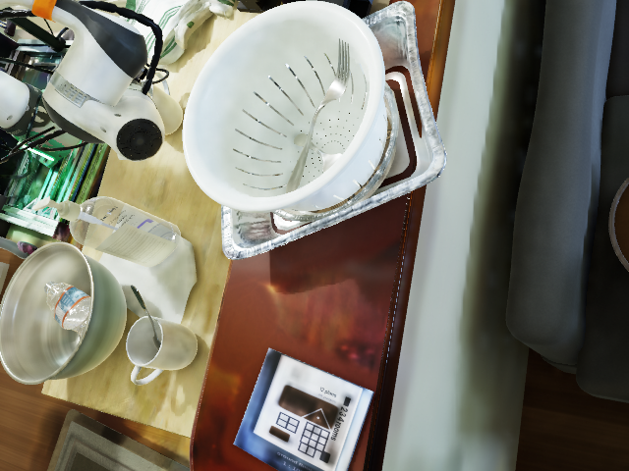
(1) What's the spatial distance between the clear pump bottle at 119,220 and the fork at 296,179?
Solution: 15.4 inches
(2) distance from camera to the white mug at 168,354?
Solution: 39.2 inches
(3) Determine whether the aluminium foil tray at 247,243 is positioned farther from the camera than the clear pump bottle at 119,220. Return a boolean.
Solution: False
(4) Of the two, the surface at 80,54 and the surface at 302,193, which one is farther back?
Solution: The surface at 80,54
